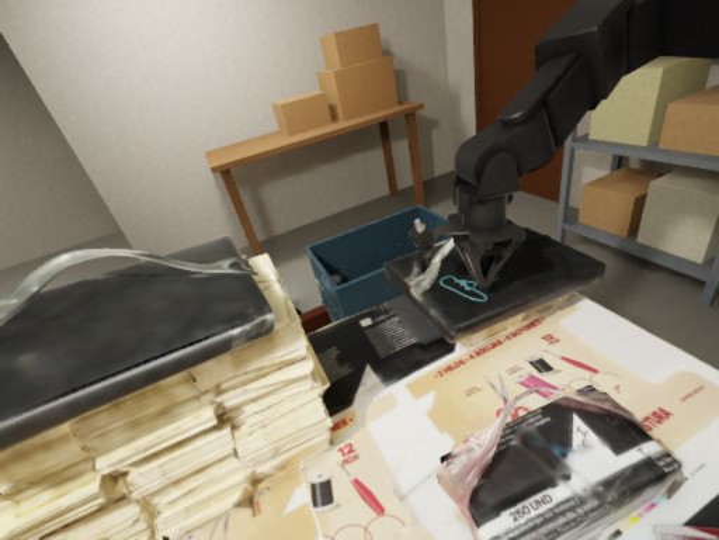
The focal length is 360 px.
The z-distance from the camera to pixel column 627, row 442 is 38.8 cm.
Between pixel column 45, row 366 and pixel column 65, row 466, the one that lies farther from the camera is pixel column 65, row 466.
distance from pixel column 400, row 325 to the black packet at column 530, row 464 is roughly 33.2 cm
The distance from the camera to the black packet at column 530, row 464 is 38.6 cm.
Seen from the camera, of pixel column 121, row 349 and pixel column 400, row 325 the further one is pixel column 400, row 325.
Seen from the camera, pixel column 700, row 138 lies at a depth of 152.7 cm.
A string stretched from pixel column 700, row 138 to pixel column 121, row 349 would measure 213.6 cm.
